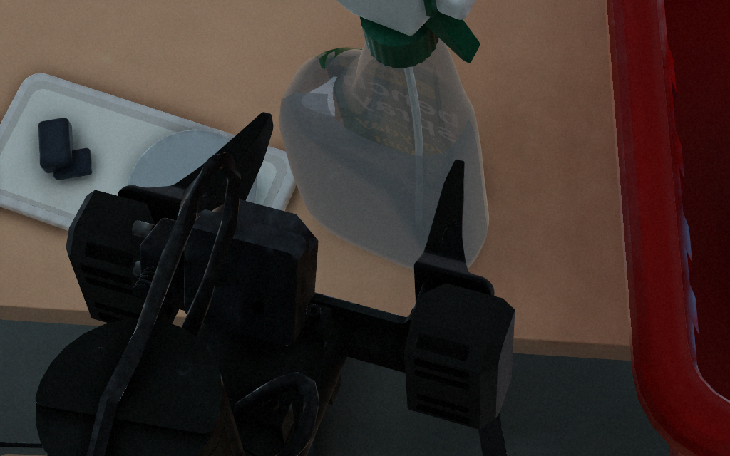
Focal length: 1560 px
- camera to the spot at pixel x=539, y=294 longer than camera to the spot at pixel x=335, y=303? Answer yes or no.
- yes
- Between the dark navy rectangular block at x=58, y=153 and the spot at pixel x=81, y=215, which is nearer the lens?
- the spot at pixel x=81, y=215
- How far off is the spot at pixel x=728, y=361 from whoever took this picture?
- 80.4 centimetres
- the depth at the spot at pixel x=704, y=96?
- 86.2 centimetres
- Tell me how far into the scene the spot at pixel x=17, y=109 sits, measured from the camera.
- 90.9 centimetres
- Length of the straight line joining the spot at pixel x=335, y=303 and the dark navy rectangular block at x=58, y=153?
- 34.6 centimetres
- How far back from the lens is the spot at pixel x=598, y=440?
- 165.1 centimetres
